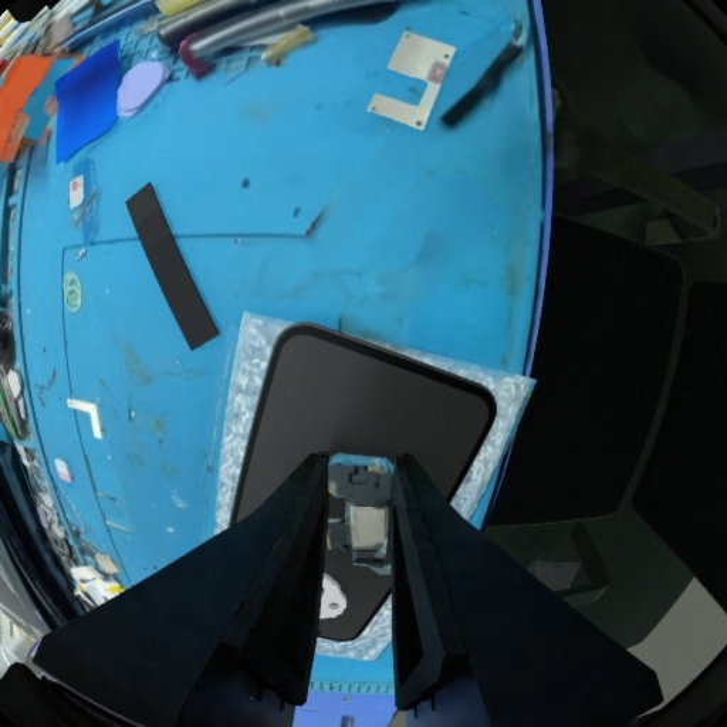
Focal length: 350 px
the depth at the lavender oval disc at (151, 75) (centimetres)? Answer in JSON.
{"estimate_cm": 7.8}
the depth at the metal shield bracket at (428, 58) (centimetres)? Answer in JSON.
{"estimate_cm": 8.0}
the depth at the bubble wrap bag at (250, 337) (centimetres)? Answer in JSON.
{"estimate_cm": 9.9}
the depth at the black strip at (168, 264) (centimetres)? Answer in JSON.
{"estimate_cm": 9.8}
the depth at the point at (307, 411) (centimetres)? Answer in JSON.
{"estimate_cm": 10.2}
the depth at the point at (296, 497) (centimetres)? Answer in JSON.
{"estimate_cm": 6.5}
